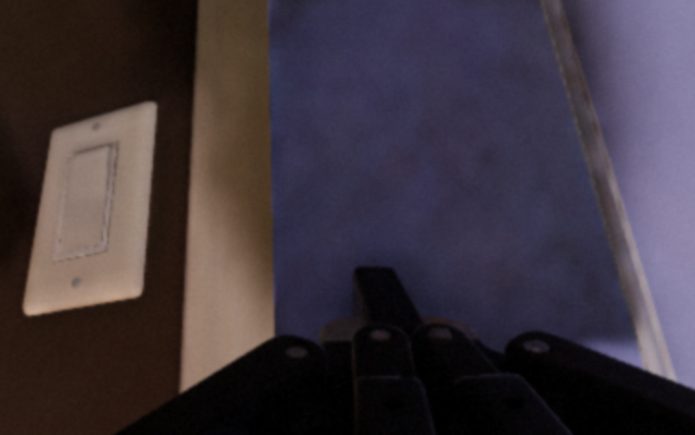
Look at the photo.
closest between point (565, 406) and point (480, 238) = Point (565, 406).
closer: point (19, 54) or point (539, 360) = Point (539, 360).
point (297, 220) depth (from camera) = 19.7 cm.
relative depth point (35, 35) wrt point (343, 413) = 28.4 cm.
distance point (343, 413) to point (19, 54) = 39.5 cm.
